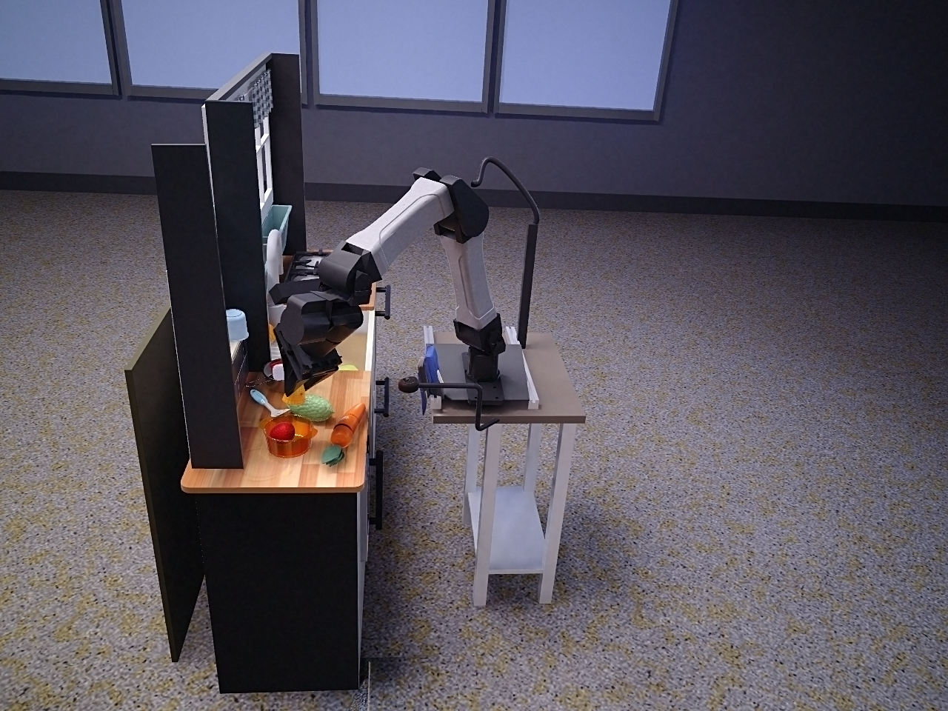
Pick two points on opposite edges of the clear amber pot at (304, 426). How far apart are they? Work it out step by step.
Real size: about 8.3 cm
Edges: (266, 443), (313, 425)
Size in pixels = sqrt((313 - 266)^2 + (443 - 425)^2) = 50 px
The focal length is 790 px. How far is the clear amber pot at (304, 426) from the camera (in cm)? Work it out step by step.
Depth = focal length * real size / size in pixels = 790 * 8.3 / 50 = 131.1 cm
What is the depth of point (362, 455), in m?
1.35
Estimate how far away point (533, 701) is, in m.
1.55
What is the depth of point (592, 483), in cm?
220.2
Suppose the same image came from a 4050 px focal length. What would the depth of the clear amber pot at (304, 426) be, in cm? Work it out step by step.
Depth = focal length * real size / size in pixels = 4050 * 8.3 / 50 = 672.3 cm
